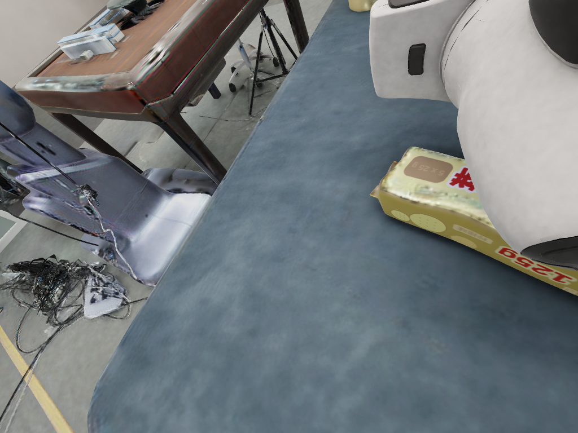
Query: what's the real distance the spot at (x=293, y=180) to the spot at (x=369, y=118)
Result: Approximately 13.6 cm.
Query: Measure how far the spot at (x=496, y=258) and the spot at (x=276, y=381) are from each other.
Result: Approximately 21.4 cm.
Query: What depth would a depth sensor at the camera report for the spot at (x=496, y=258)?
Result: Approximately 20.6 cm.
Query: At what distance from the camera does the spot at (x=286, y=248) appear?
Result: Approximately 28.5 cm.
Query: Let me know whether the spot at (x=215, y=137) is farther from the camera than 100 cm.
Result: Yes.
